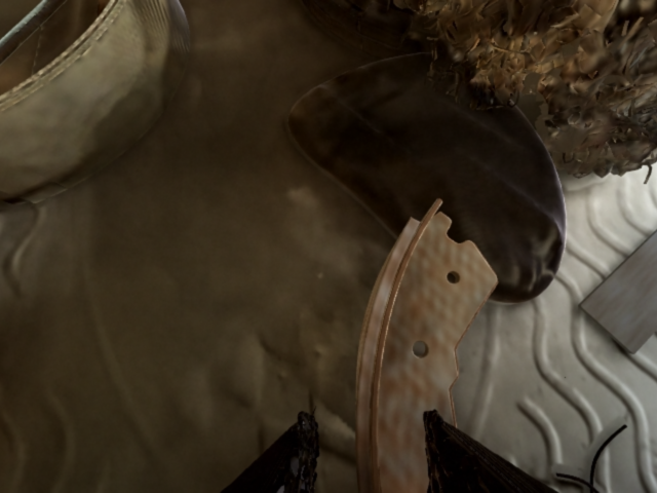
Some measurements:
**how far past the black wire located at <601, 449> is the surface at <84, 245>, depth-wise**
About 0.046 m

**distance camera the grey metal strip located at <647, 297>**
About 0.097 m

**From this vantage point, how far off is the mottled tan brake shoe located at <407, 305>?**
About 0.084 m

**how far away is the surface at <646, 317> from the camera in this shot**
About 0.095 m

